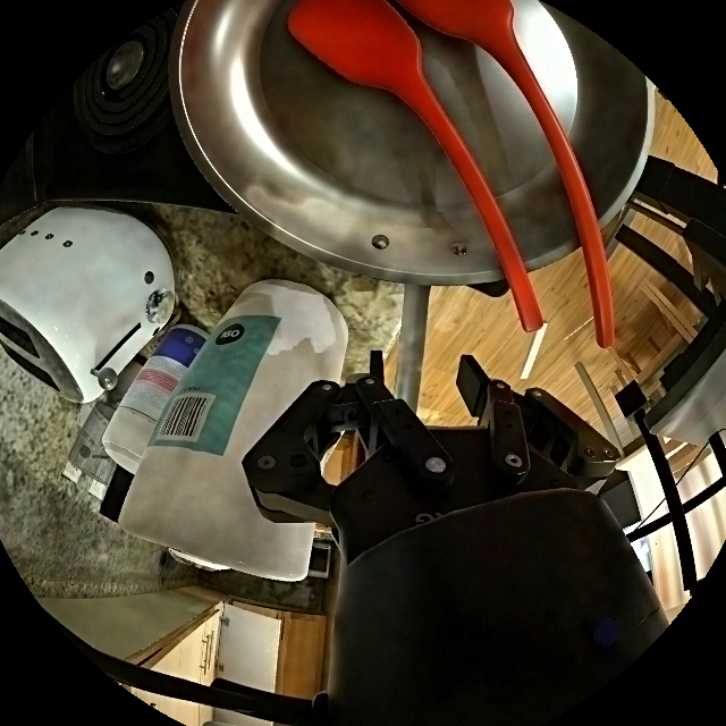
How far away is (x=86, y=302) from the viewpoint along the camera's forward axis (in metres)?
0.154

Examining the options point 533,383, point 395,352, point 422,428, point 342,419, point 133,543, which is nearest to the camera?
point 422,428

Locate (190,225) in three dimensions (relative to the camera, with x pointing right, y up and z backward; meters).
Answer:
(-0.199, 0.158, -0.249)

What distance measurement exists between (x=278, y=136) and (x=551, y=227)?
200 millimetres

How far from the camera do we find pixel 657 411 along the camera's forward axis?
175 millimetres

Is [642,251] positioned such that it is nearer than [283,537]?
No

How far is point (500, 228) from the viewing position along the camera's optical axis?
0.460 feet

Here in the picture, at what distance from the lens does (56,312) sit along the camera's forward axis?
0.413ft

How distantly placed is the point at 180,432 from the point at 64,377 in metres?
0.161

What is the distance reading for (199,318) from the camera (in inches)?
13.66

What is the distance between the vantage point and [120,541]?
0.519 meters

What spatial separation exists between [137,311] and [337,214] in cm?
22.8

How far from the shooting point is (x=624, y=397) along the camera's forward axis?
1.467 feet

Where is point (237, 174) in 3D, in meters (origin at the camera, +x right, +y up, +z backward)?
(-0.080, 0.120, -0.136)

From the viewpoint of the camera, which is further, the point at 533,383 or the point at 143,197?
the point at 533,383

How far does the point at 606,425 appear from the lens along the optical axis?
45.09 inches

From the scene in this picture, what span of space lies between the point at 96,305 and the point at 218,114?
0.191 metres
